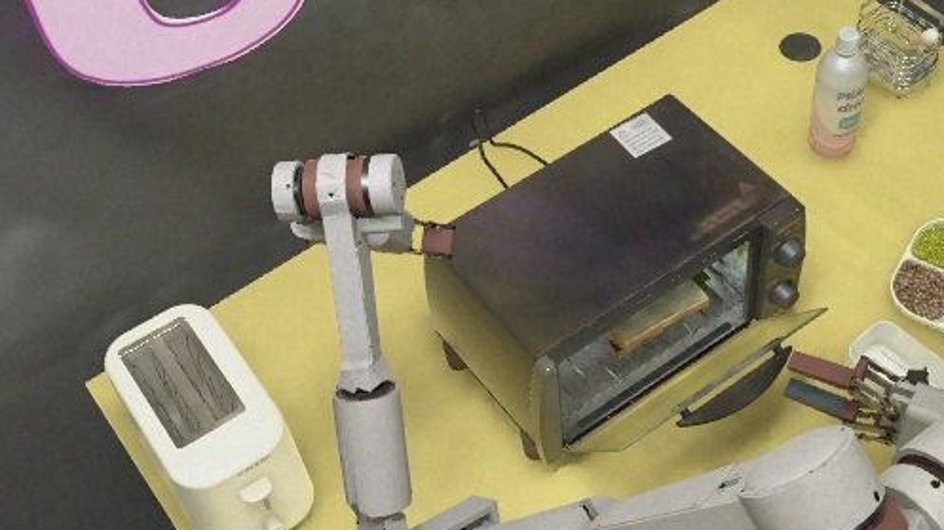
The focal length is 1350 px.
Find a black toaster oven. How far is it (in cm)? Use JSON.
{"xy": [652, 215], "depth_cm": 146.8}
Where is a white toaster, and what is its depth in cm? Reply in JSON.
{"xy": [234, 451], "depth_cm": 136.0}
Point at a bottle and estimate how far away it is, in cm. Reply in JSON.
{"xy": [840, 73], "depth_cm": 166.2}
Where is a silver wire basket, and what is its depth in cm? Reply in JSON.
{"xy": [893, 71], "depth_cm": 186.9}
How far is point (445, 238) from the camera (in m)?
1.25
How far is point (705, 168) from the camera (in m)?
1.51
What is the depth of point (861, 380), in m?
1.28
